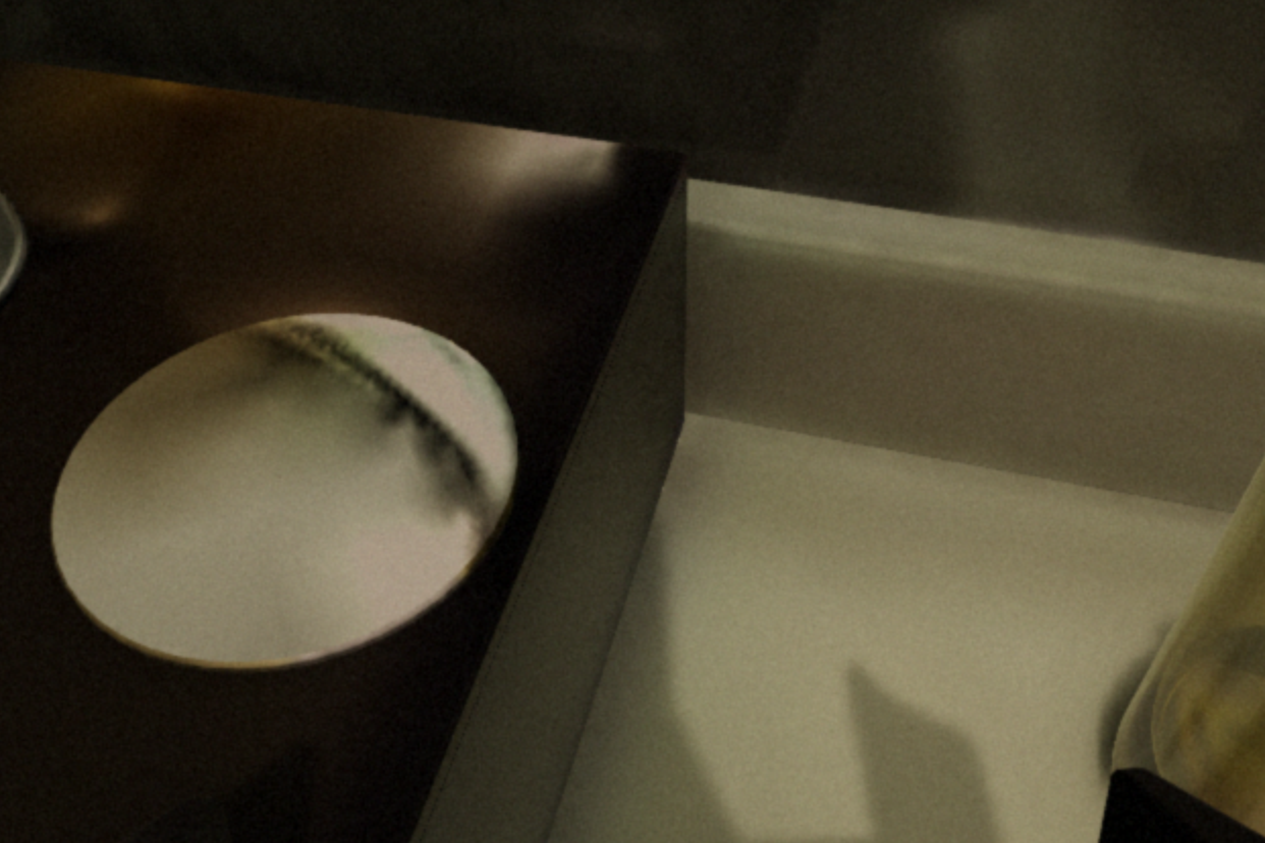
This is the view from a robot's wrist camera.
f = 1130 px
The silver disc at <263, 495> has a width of 7cm.
